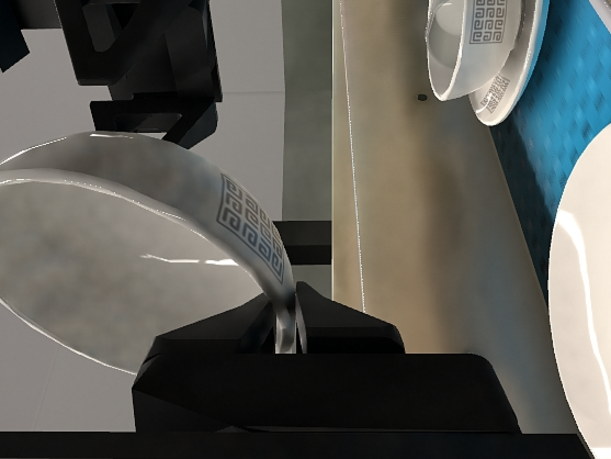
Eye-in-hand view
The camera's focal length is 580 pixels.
**Question:** How far is the spot at (432, 359) from where the picture was taken? (in inches)
**Answer:** 4.4

**Question:** Taking depth into account, what's the distance between the spot at (541, 365) and the spot at (121, 66)? (in inches)
**Answer:** 11.1

**Question:** How far does the spot at (378, 414) sit from the spot at (556, 427)? (in inches)
**Answer:** 10.3

**Question:** what is distance between the spot at (1, 221) and the spot at (432, 359)
(in inches)
**Answer:** 6.1

